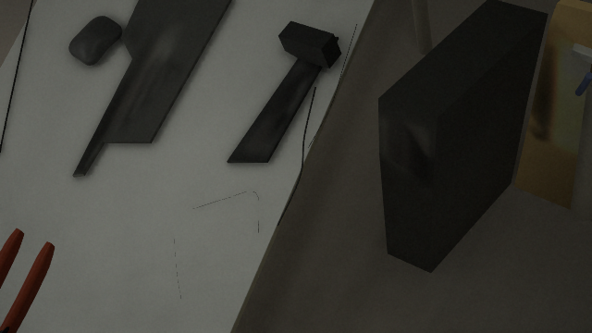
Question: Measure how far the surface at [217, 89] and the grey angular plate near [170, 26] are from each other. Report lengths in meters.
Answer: 0.17 metres.

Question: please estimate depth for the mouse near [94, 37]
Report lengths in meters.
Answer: 2.38 metres.

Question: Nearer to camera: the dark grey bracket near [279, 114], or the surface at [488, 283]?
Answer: The dark grey bracket near [279, 114].

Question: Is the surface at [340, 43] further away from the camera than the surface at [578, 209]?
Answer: No.

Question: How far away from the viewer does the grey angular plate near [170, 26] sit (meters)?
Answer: 2.39 metres.

